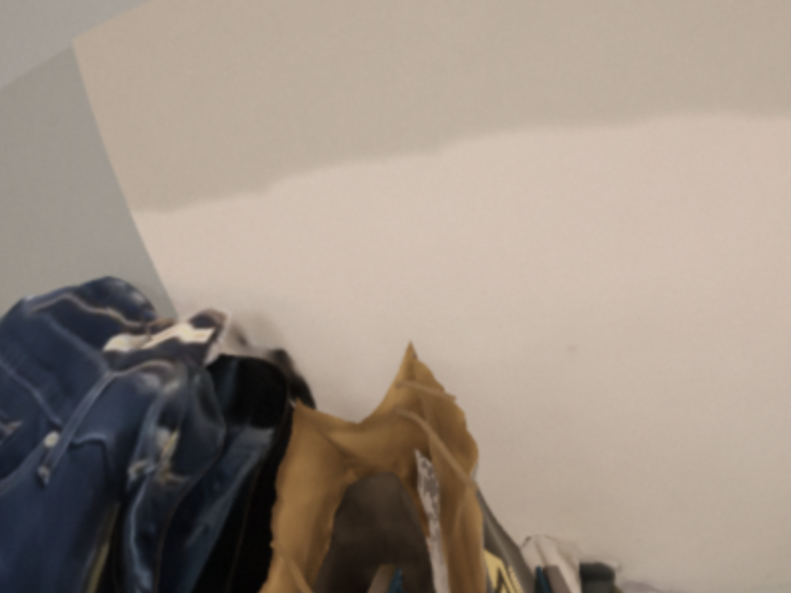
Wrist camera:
In the end effector's own frame, reaching point (x=412, y=378) takes a move of 3 centimeters to the left, 8 centimeters up and 9 centimeters forward.
Laterally, point (x=247, y=551) lies away from the gripper tips by 10 centimeters to the left.
You point straight at point (x=315, y=432) after moving 9 centimeters to the left and 5 centimeters up.
Measured along the approach axis, the fingertips are short of point (x=247, y=551) by 3 centimeters.
